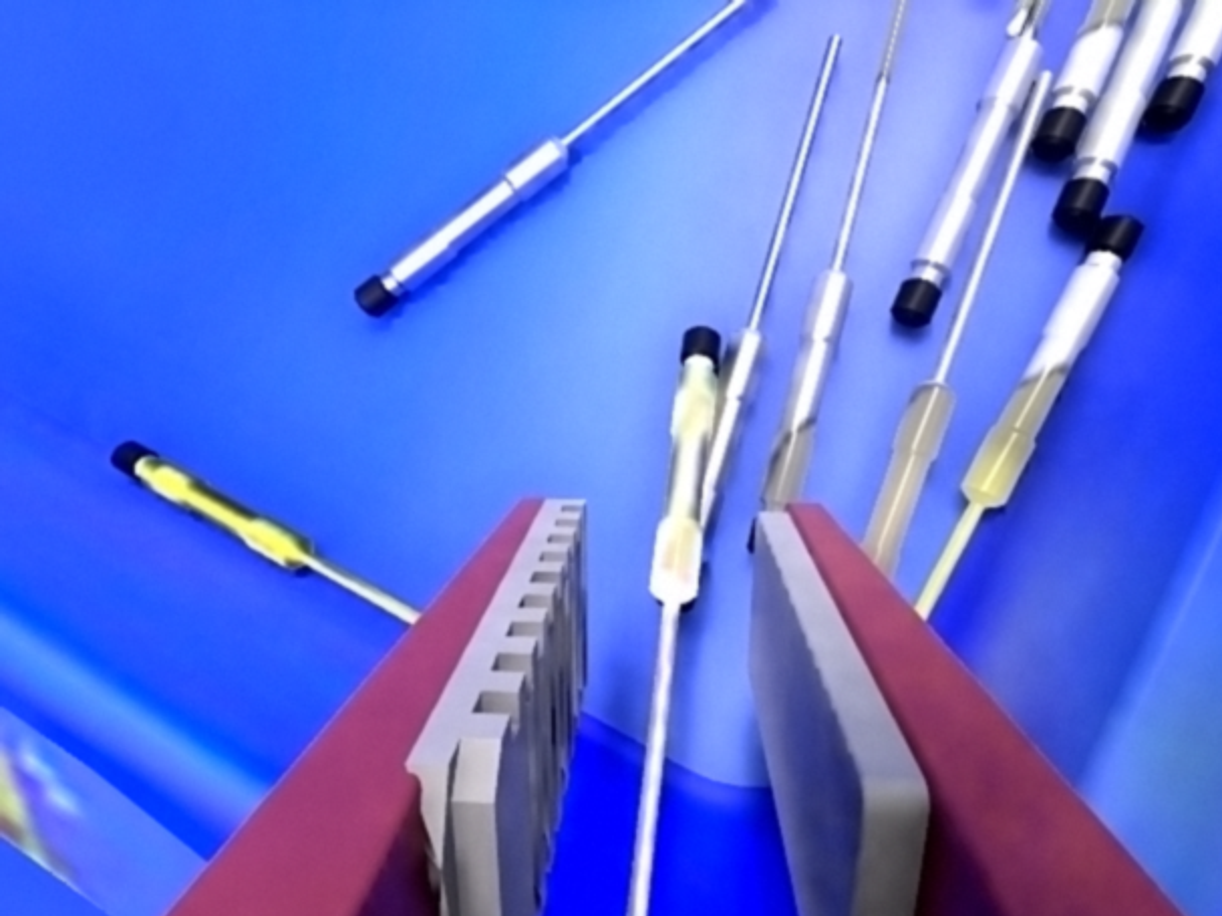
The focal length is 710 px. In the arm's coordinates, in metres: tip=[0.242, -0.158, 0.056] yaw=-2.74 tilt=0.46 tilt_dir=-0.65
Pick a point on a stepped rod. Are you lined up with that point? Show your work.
Stepped rod: at (679, 552)
Where the gripper would land: (720, 583)
Gap right in the picture ≈ -0.003 m
Gap up in the picture ≈ 0.004 m
Picture right, in the arm's axes = (cos(yaw), sin(yaw)) = (cos(-2.74), sin(-2.74)) = (-0.920, -0.391)
Picture up, in the arm's axes = (-sin(yaw), cos(yaw)) = (0.391, -0.920)
Move = gap right * picture right + gap up * picture up = -0.003 * (-0.920, -0.391) + 0.004 * (0.391, -0.920) = (0.004, -0.003) m
Goal = tip + move = (0.242, -0.158) + (0.004, -0.003) = (0.246, -0.161) m
Distance to move = sqrt(0.004^2 + (-0.003)^2) = 0.005 m
Lined up (within 0.02 m)? 0.005 < 0.02, so yes
